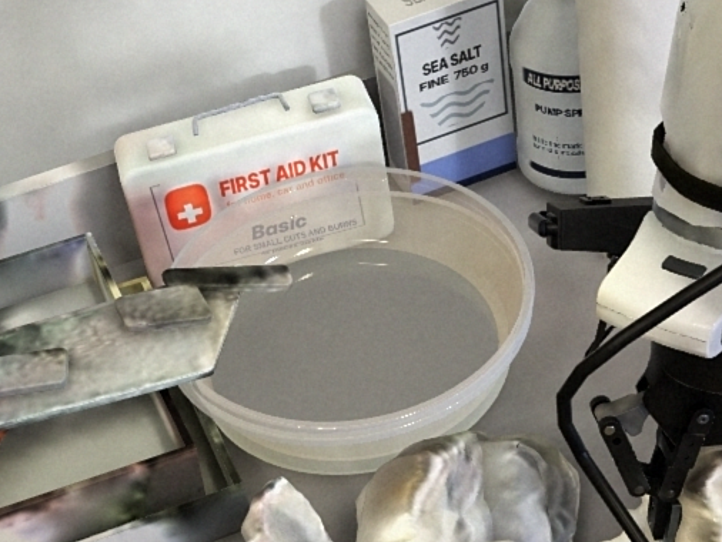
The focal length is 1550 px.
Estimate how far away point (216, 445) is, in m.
1.053
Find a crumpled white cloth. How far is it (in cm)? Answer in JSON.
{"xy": [453, 525], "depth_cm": 93.5}
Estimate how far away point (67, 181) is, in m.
1.217
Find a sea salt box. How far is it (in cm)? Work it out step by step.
Pixel: (423, 49)
Edge pixels: (378, 87), (507, 67)
Span in the image = √((507 - 378)² + (87 - 67)²) = 131 px
True span ≈ 10.1 cm
Depth = focal length × true span / span in the image = 1550 × 10.1 / 131 = 119.5 cm
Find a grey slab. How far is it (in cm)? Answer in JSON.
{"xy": [153, 323], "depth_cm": 106.2}
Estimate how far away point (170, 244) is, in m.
1.204
